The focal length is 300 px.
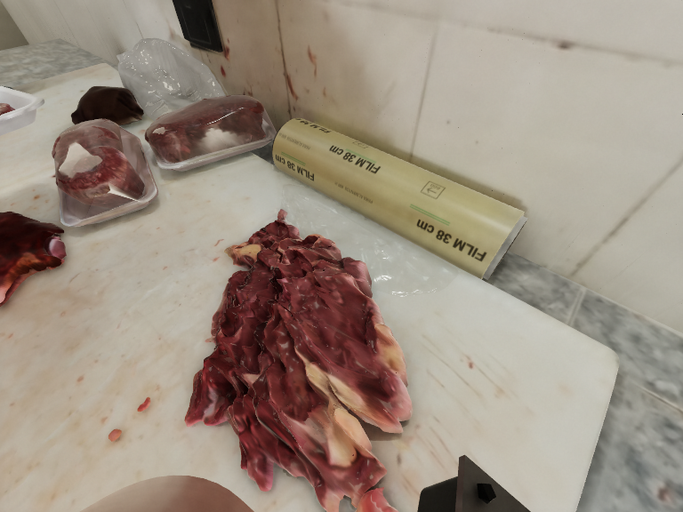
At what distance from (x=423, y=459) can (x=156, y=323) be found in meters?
0.301

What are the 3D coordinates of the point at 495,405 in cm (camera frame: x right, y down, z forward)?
(13.7, 13.3, 26.8)

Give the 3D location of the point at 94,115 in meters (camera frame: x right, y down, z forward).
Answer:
(-0.481, -0.275, 0.587)

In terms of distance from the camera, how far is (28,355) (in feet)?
1.030

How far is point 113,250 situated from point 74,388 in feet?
0.613

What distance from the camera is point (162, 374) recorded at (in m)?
0.298

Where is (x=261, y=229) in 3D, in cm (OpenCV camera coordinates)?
(-11.0, -3.6, 41.6)

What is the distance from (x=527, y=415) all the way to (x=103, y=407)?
1.254ft

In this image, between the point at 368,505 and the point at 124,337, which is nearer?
the point at 368,505

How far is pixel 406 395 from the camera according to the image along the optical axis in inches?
9.56

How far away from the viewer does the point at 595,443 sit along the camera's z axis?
0.806 ft

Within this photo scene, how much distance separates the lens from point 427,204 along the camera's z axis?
37.1 cm

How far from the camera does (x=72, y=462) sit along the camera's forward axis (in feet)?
0.824

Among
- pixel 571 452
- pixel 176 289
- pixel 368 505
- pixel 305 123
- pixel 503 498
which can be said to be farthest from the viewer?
pixel 305 123

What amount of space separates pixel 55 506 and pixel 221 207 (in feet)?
1.166

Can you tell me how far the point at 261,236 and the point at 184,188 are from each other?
0.195 metres

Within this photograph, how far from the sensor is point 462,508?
6.4cm

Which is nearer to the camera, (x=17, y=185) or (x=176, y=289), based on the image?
(x=176, y=289)

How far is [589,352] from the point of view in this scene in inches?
11.61

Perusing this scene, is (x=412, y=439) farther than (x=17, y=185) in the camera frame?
No

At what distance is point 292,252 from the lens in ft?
1.030

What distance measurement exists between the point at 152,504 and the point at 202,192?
51.5cm

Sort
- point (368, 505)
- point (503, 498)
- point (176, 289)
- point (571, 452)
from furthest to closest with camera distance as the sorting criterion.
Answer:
point (176, 289) → point (571, 452) → point (368, 505) → point (503, 498)
